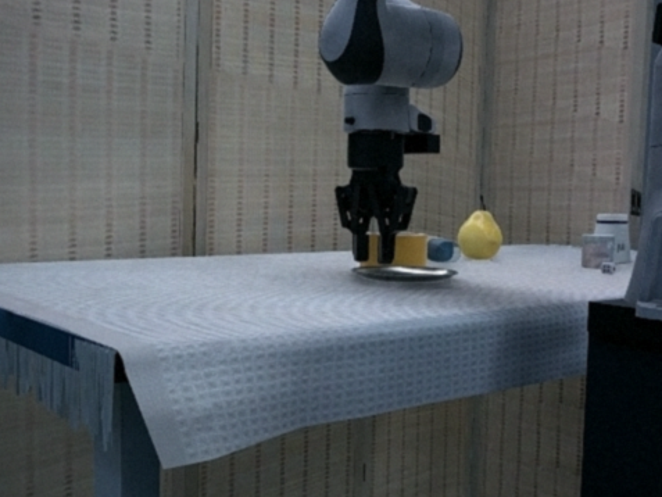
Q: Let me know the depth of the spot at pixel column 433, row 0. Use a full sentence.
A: The spot at pixel column 433, row 0 appears at a camera distance of 6.8 feet.
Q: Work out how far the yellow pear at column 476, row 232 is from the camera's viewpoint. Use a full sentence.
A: The depth of the yellow pear at column 476, row 232 is 4.9 feet.
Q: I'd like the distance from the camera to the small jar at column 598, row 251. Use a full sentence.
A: The distance from the camera to the small jar at column 598, row 251 comes out to 4.5 feet.
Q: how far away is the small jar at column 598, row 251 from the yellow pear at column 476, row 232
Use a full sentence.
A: Measured point to point, the yellow pear at column 476, row 232 and the small jar at column 598, row 251 are 0.7 feet apart.
